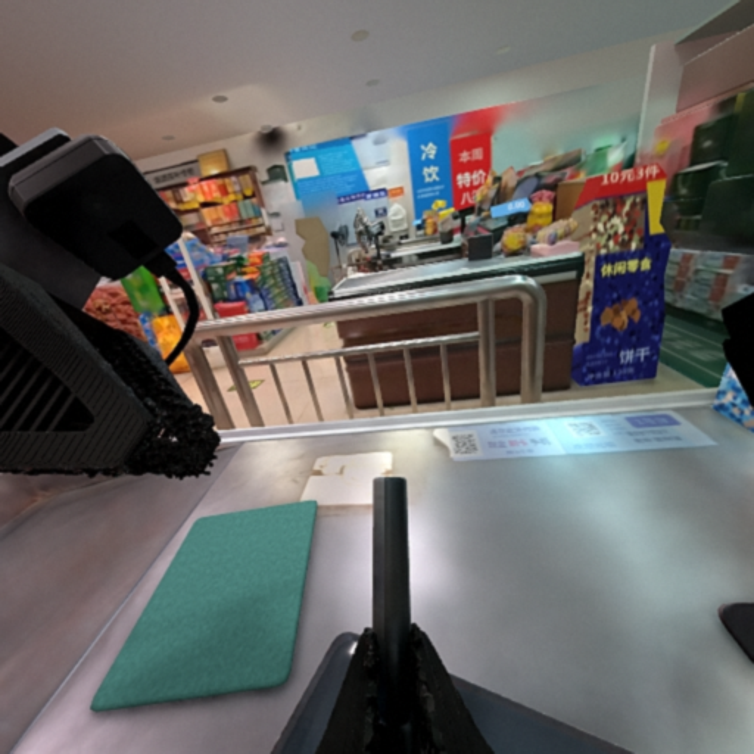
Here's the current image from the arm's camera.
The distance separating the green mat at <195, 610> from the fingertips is 315 mm.
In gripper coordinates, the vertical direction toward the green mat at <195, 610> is down.
